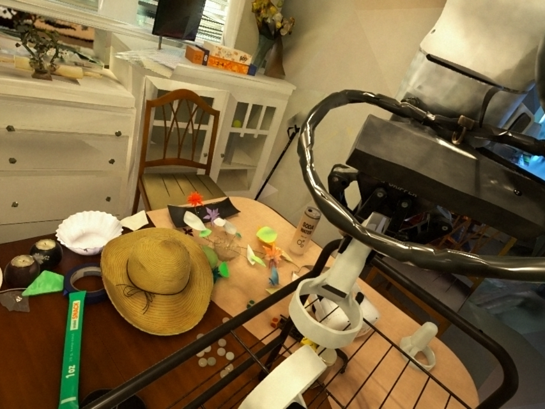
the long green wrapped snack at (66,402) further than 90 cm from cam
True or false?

False

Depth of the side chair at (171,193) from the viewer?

178.9 cm

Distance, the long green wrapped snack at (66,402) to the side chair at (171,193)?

131.4 cm

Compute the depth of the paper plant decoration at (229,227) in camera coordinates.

103.6 cm

